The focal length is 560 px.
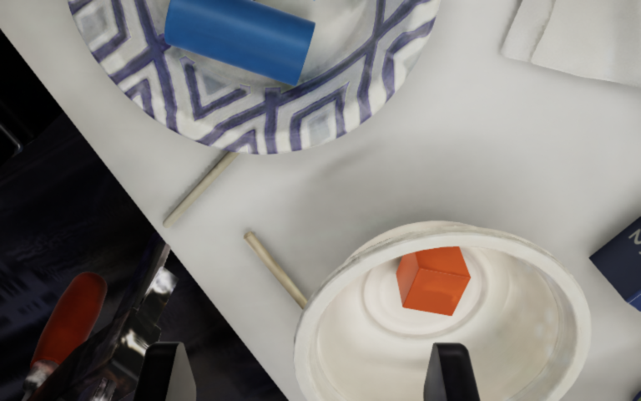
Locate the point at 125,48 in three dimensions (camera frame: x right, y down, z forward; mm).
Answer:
(-82, -64, 236)

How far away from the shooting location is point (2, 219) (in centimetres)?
118.9

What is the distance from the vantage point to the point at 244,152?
0.25m

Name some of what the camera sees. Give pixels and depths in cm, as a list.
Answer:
- chopstick (223, 164): 29.5 cm
- blue cylinder (191, 28): 23.3 cm
- wooden stick (250, 241): 31.9 cm

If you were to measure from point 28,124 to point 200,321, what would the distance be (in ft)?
3.21

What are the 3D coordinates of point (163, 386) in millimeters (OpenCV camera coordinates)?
(-30, 35, 106)

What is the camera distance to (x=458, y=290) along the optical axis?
303 millimetres

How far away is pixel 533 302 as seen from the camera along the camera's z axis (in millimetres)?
322

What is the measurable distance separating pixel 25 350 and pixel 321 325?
1.31m

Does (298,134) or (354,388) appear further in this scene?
(354,388)

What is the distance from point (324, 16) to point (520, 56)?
0.10 meters

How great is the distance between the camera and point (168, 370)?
109 millimetres

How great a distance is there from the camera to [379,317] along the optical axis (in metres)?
0.35

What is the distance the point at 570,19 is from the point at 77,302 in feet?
1.02

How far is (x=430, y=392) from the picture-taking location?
119 mm

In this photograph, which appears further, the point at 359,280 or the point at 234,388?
the point at 234,388

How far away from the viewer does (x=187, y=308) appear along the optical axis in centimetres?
132.1

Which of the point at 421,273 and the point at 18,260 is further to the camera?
the point at 18,260
